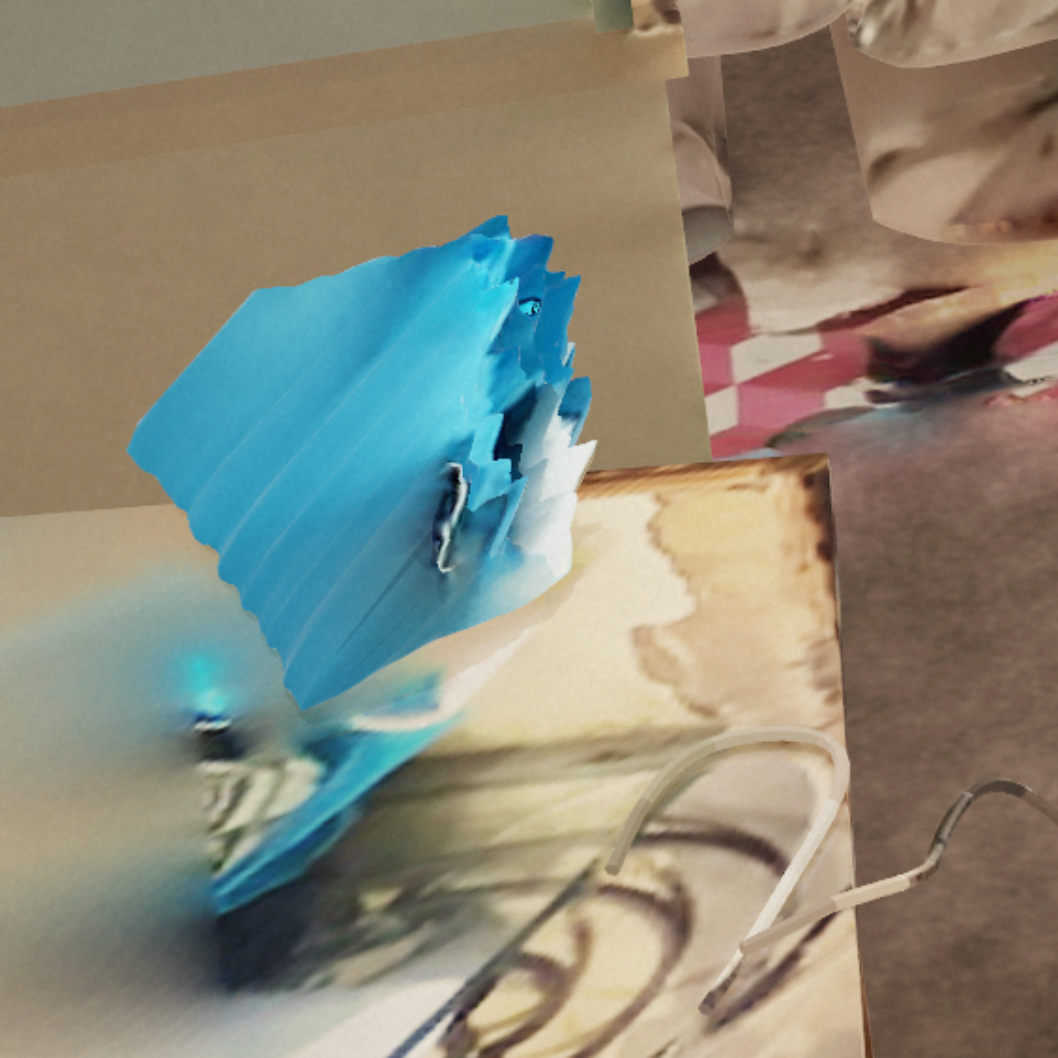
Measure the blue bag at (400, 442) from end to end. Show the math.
Physical size ≈ 15.3 cm
Edges: (198, 541), (572, 359)
Size in pixels = sqrt((572 - 198)^2 + (541 - 359)^2) = 416 px
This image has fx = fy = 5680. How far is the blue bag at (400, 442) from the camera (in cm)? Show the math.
Depth = focal length * physical size / size in pixels = 5680 * 15.3 / 416 = 208.9 cm
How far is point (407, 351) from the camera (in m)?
2.077
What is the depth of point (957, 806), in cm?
198.6
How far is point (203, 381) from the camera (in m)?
2.131
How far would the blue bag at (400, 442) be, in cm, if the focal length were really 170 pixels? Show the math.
Depth = focal length * physical size / size in pixels = 170 * 15.3 / 416 = 6.3 cm
